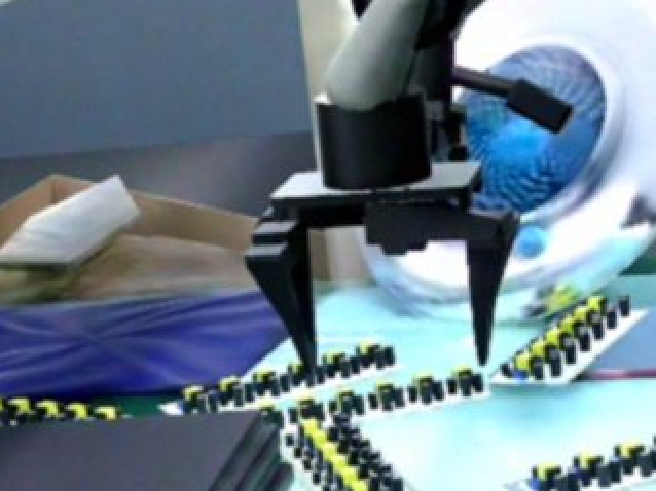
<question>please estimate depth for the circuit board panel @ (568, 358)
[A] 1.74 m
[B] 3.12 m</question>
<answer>[A]</answer>
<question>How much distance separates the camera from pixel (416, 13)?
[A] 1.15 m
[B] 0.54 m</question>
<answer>[A]</answer>
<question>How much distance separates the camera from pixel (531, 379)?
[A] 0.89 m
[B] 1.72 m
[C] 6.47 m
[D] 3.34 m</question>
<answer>[B]</answer>
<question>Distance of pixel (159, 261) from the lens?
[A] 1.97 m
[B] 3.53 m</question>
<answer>[B]</answer>
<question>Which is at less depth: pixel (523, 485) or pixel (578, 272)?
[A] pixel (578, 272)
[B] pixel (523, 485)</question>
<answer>[B]</answer>
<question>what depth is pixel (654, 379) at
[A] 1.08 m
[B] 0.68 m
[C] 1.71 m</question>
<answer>[C]</answer>
